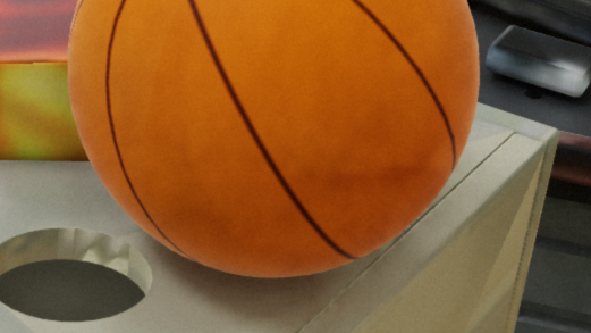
For the log: distance between the orange toy at (343, 59) and the spot at pixel (572, 5)? Give it in inches. Round it. The spot at pixel (572, 5) lies at a distance from the orange toy at (343, 59) of about 11 inches.
For the log: distance between the spot at pixel (79, 243) and the spot at pixel (543, 324)? Give it in inches. Round it. The spot at pixel (543, 324) lies at a distance from the spot at pixel (79, 243) of about 8 inches.
For the log: distance between the spot at pixel (457, 308) and the spot at pixel (263, 101)? Give it in inches. Round it. The spot at pixel (263, 101) lies at a distance from the spot at pixel (457, 308) of about 3 inches.
How far does the spot at pixel (263, 101) lie from the point of view of this shot? Give it in inches. Round it. From the lens, the spot at pixel (263, 101) is about 7 inches away.
Which is further off, the orange toy at (343, 59) or the spot at pixel (457, 308)? Of the orange toy at (343, 59) and the spot at pixel (457, 308), the more distant from the viewpoint is the spot at pixel (457, 308).
checking depth order, the spot at pixel (572, 5) or the spot at pixel (125, 53) nearer the camera? For the spot at pixel (572, 5) versus the spot at pixel (125, 53), closer to the camera is the spot at pixel (125, 53).
